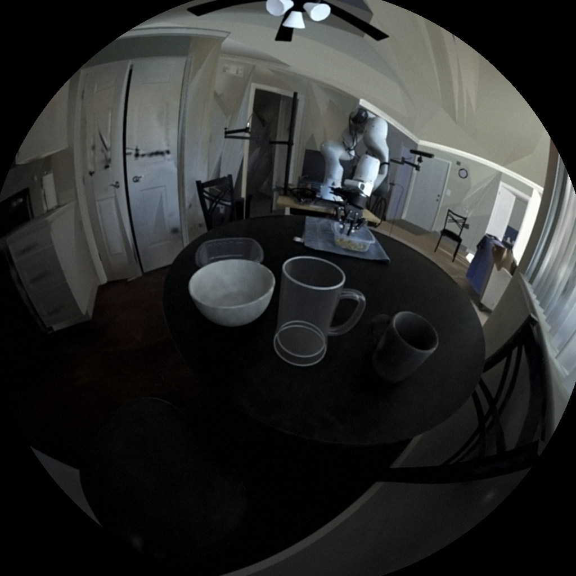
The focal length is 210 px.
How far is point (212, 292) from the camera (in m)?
0.43
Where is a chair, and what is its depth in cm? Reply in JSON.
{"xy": [204, 504], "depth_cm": 26.3}
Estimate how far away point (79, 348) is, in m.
0.93
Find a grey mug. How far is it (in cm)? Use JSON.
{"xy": [417, 333], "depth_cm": 30.8}
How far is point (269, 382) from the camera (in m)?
0.30
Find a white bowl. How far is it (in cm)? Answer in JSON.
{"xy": [233, 302], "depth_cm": 43.3}
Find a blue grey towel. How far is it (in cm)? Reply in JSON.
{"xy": [313, 239], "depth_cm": 78.5}
